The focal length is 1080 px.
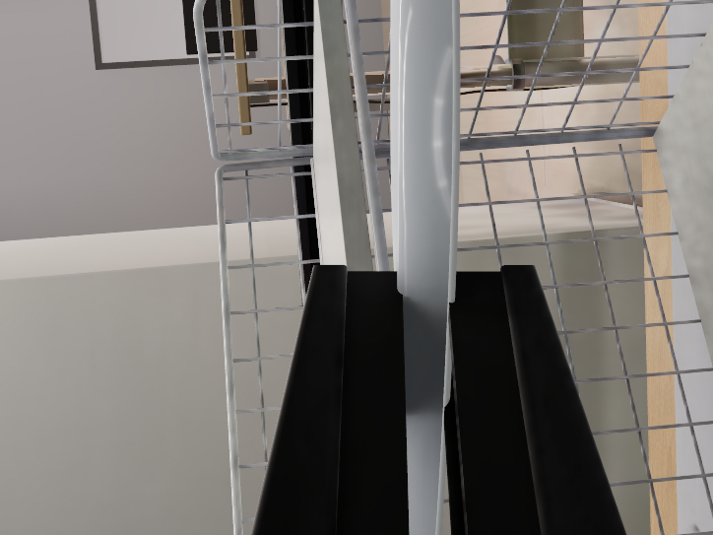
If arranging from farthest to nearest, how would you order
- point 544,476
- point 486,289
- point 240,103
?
point 240,103 → point 486,289 → point 544,476

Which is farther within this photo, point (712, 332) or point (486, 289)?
point (712, 332)

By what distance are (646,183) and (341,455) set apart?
2.013ft

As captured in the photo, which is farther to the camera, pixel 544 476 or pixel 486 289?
pixel 486 289

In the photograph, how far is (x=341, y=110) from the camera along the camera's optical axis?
1.309ft

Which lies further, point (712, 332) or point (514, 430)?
point (712, 332)

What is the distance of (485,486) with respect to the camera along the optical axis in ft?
0.383

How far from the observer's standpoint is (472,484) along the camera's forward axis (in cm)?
11.7

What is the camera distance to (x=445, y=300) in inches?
5.61

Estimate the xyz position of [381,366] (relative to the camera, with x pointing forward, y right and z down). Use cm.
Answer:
(13.2, 0.3, 1.2)

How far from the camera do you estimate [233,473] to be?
19.41 inches

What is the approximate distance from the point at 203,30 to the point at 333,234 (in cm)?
10.8

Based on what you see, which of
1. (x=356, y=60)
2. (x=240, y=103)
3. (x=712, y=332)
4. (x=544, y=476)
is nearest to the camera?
(x=544, y=476)

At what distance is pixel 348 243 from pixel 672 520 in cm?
42.3

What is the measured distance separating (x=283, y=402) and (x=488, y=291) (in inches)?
1.33

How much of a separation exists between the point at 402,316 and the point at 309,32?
1102mm

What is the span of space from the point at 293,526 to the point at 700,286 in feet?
1.492

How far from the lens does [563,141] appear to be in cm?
57.4

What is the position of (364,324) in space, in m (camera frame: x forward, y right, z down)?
(0.139, 0.001, 0.007)

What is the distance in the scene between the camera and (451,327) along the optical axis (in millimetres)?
138

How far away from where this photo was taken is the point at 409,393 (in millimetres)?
153

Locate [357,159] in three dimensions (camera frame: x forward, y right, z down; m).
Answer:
(0.391, 0.001, -0.039)

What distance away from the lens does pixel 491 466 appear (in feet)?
0.390
